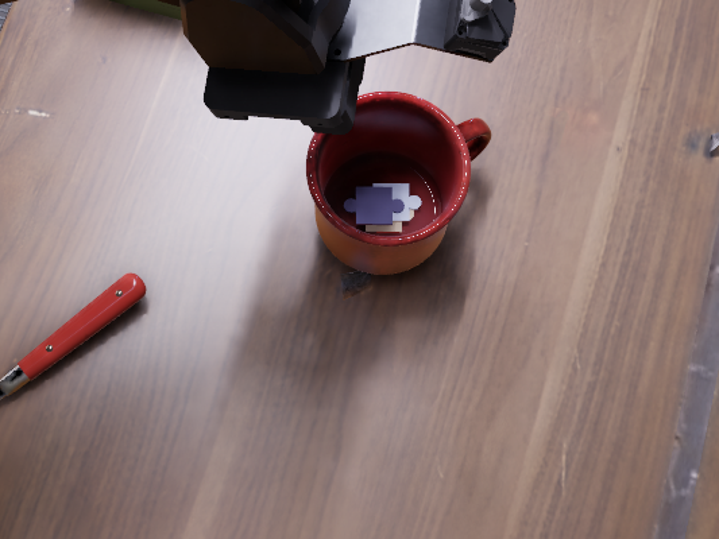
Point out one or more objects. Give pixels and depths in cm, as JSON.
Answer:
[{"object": "red cup", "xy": [428, 154], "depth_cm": 80.9}]

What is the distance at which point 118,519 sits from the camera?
2.538 ft

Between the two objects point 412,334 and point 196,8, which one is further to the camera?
point 412,334

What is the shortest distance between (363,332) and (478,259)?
84mm

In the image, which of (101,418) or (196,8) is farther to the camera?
(101,418)

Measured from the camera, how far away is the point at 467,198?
0.836 meters

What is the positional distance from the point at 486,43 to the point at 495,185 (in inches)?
9.58

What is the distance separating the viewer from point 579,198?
839 millimetres

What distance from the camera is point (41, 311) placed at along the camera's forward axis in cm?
80.6

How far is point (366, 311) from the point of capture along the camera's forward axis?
814mm

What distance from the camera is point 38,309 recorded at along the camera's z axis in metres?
0.807

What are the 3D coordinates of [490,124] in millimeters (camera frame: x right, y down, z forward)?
(82, -91, 851)

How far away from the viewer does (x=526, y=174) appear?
0.842 metres

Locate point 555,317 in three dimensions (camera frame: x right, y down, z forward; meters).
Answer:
(0.118, 0.029, 0.817)

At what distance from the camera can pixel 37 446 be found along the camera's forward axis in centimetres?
78.4

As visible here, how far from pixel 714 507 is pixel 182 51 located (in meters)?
0.426

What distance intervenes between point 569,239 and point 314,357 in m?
0.173
